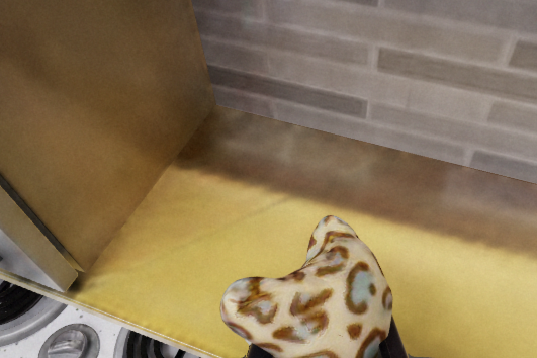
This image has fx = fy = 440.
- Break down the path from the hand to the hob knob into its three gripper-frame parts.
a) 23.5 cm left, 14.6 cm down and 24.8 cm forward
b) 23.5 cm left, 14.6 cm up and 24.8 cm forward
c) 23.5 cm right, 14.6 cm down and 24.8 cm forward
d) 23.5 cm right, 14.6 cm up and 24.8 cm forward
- a)
